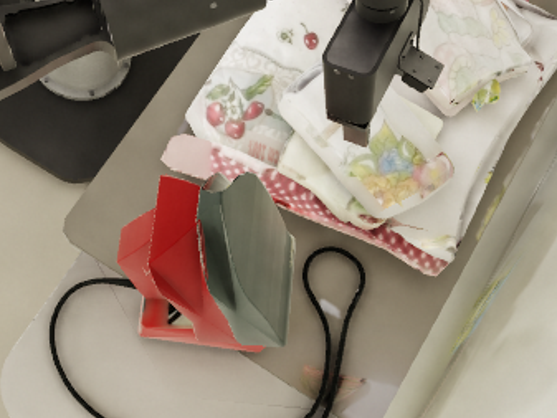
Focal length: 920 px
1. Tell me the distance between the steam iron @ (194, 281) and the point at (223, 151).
261 millimetres
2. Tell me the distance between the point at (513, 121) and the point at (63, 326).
561 millimetres
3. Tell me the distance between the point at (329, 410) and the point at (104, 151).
1056 millimetres
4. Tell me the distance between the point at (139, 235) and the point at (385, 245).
320 millimetres
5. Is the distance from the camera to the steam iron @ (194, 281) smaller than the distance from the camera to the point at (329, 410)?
yes
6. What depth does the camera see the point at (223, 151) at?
989 millimetres
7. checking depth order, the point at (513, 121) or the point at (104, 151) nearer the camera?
the point at (513, 121)
